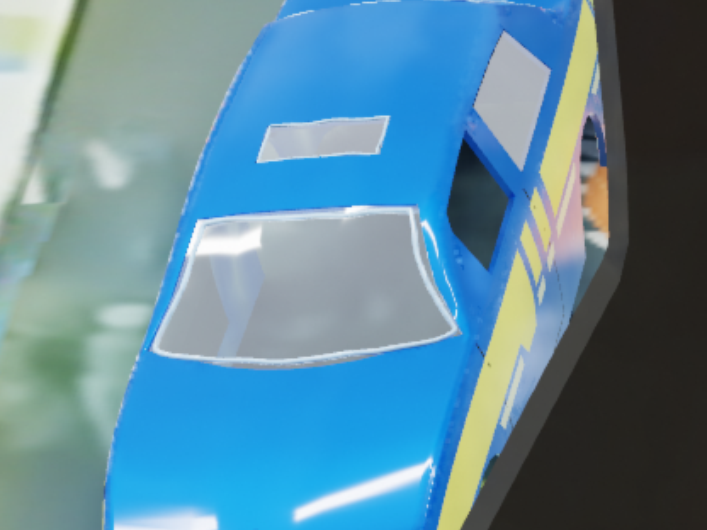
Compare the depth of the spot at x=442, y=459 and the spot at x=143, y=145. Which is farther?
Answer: the spot at x=143, y=145
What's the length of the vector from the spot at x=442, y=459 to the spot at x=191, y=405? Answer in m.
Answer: approx. 0.034 metres
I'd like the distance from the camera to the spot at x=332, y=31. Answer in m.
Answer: approx. 0.512 metres
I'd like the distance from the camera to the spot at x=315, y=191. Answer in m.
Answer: approx. 0.482 metres
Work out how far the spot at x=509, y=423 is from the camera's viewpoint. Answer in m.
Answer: approx. 0.476 metres
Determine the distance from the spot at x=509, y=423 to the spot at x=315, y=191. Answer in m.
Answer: approx. 0.038 metres
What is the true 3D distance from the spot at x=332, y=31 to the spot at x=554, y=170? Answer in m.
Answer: approx. 0.035 metres
